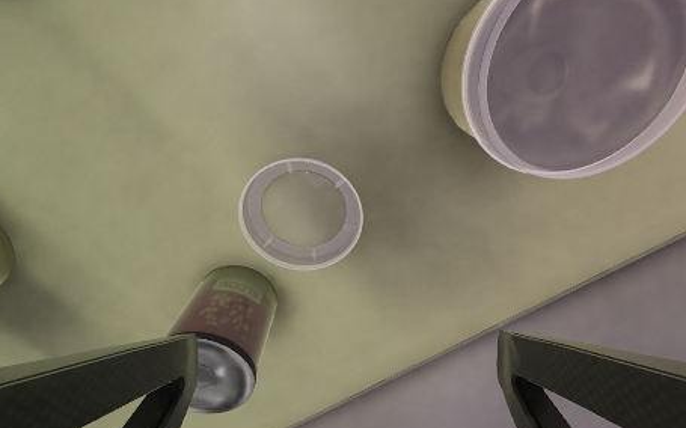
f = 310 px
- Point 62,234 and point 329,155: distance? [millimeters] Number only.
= 182
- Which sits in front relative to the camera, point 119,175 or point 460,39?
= point 460,39
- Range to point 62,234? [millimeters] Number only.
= 205
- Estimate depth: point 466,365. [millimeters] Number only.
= 228
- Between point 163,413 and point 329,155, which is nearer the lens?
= point 163,413
